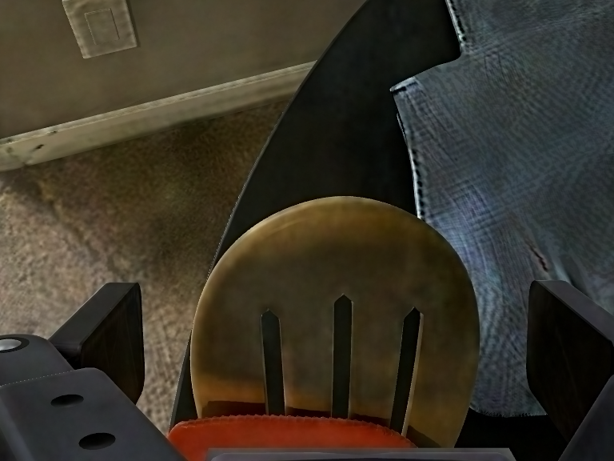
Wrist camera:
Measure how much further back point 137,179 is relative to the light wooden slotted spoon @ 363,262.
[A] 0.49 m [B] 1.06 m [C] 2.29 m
B
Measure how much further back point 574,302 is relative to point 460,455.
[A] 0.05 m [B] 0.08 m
A
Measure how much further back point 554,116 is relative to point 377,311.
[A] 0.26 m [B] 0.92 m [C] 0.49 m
A
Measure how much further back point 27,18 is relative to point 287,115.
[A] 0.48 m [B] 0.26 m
A
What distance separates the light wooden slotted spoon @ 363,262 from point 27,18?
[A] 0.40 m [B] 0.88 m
B
